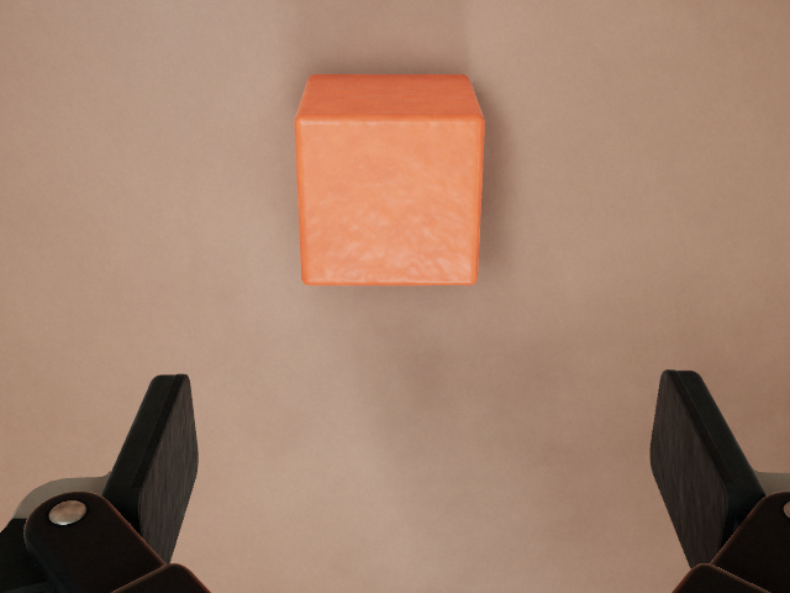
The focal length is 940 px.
Question: distance from fingertips to the orange block? Reply in plain English.
Answer: Measured from the fingertips, the orange block is 8.4cm away.

Question: Along the approach vector, what's the offset from the TCP to the spot at column 767, row 290? Reply in plain English.
Answer: The approach depth from the fingertips to the spot at column 767, row 290 is about 13.5cm.

Question: Could you tell me the side and height adjustment to line the gripper up with the spot at column 259, row 586? Reply in plain English.
Answer: To line the gripper up with the spot at column 259, row 586, it should move 6.1cm to the left and 18.1cm down.

